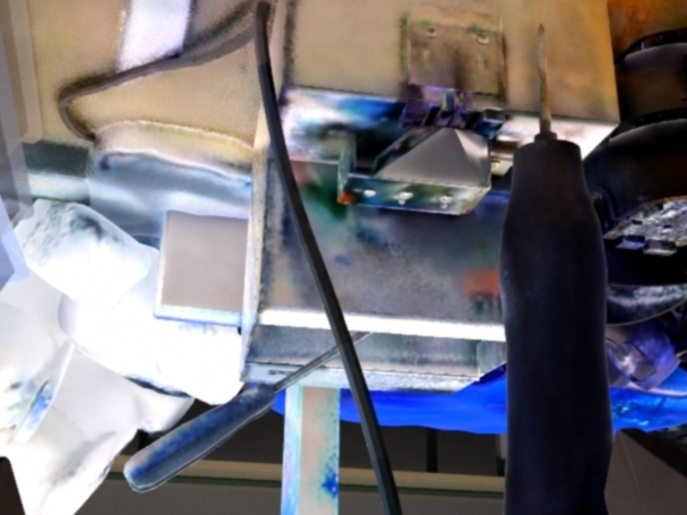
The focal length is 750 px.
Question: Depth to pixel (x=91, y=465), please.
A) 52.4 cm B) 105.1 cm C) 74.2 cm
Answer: A

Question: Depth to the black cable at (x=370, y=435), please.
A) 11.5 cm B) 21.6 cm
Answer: B

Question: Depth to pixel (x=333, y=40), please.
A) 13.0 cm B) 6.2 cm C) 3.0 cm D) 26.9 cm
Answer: D

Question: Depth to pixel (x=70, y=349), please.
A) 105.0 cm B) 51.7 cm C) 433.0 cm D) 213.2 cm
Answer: B

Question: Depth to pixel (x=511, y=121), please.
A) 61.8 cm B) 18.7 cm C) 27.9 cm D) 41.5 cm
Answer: C

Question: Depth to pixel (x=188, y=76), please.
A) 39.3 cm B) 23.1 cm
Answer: A

